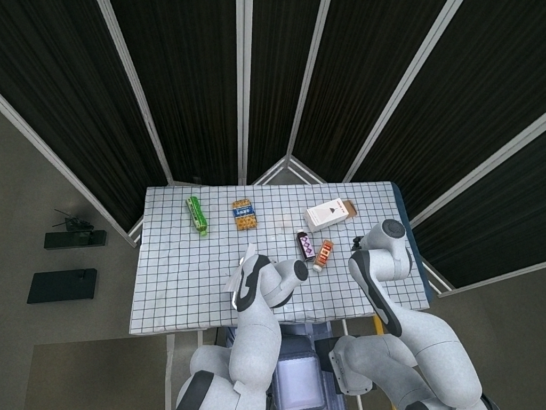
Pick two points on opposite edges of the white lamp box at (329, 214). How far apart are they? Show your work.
Actual span ≈ 11.7 cm
Edge pixels: (325, 202), (333, 223)
Apparent span = √((333 − 325)² + (223 − 202)²) = 22 px
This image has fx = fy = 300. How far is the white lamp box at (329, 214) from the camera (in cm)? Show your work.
Depth = focal length × actual span ÷ apparent span = 300 × 11.7 ÷ 22 = 159.5 cm
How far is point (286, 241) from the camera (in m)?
1.50
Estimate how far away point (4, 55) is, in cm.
88.9
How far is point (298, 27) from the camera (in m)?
1.37
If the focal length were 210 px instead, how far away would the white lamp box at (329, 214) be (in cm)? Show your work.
Depth = focal length × actual span ÷ apparent span = 210 × 11.7 ÷ 22 = 111.7 cm
